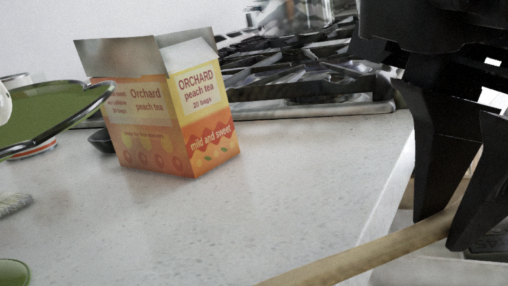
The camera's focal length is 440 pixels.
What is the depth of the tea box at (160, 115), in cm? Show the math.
True size: about 14.0 cm
Opposite edges: (143, 35), (173, 174)
Size in the image = sqrt((173 - 143)^2 + (174 - 35)^2) = 142 px
Distance from the camera = focal length * true size / size in the image = 440 * 14.0 / 142 = 43.4 cm
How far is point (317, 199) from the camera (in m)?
0.351
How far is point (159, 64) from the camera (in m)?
0.398
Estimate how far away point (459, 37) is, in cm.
14.8
